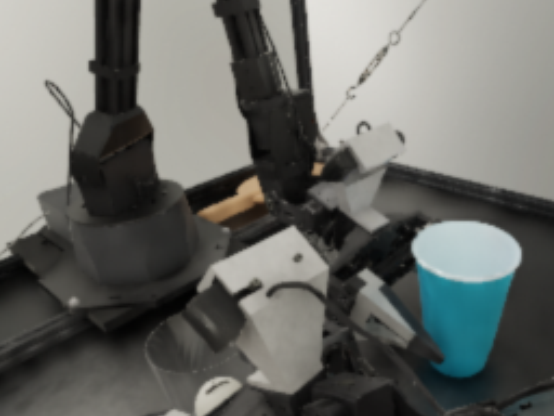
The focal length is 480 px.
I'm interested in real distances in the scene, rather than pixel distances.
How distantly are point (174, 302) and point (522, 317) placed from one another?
1.246ft

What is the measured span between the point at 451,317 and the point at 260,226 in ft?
1.142

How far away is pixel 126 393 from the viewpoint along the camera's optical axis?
0.452 m

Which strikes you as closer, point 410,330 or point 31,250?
point 410,330

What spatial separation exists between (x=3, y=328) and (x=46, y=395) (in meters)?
0.139

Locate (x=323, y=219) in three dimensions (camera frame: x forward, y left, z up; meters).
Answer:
(0.468, -0.047, -0.012)

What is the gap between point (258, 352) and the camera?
0.247m

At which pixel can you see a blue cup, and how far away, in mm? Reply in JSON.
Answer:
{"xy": [457, 321], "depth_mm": 363}

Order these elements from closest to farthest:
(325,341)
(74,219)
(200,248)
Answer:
1. (325,341)
2. (74,219)
3. (200,248)

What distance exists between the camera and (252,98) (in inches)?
18.26

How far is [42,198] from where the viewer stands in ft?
2.299

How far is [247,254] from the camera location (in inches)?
9.83

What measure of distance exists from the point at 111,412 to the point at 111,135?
0.260 m

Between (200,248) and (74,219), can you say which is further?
(200,248)

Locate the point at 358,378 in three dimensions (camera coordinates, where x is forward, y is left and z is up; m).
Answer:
(0.260, -0.046, -0.094)

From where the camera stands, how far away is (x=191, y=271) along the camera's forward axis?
0.569 m

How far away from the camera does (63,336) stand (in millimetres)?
531

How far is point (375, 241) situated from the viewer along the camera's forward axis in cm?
43.4
